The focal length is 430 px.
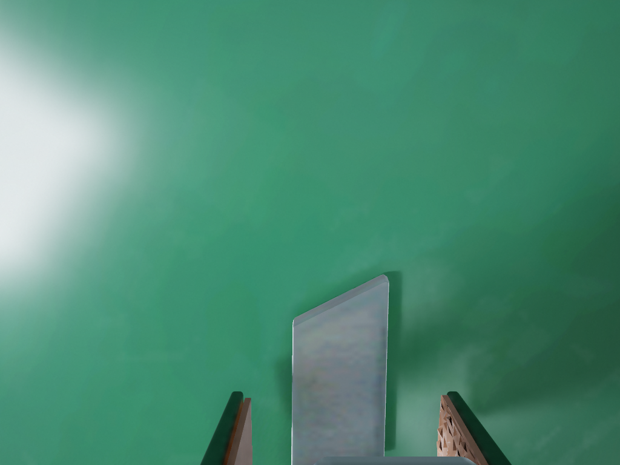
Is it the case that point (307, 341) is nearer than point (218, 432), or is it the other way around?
point (218, 432)

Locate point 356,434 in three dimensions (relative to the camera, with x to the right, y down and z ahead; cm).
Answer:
(1.7, 7.5, 16.2)

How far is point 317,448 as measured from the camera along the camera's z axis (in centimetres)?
16.4

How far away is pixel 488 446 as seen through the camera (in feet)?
0.385

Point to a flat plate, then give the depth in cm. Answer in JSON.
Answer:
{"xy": [326, 366], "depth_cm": 15.2}

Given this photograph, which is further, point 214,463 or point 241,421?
point 241,421

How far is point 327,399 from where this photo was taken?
156 millimetres

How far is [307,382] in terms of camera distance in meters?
0.154

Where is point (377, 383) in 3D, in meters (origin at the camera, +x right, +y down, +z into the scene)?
(0.024, 0.054, 0.154)

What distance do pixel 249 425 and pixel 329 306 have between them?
0.151ft

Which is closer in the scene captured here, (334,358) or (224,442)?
(224,442)

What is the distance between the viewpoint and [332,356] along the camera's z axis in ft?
0.493

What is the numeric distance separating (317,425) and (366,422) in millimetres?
18

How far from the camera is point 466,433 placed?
0.124m

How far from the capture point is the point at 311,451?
0.165 m

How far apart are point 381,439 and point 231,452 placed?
2.69 inches

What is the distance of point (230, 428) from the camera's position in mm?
125

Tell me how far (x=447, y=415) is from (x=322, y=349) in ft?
0.147
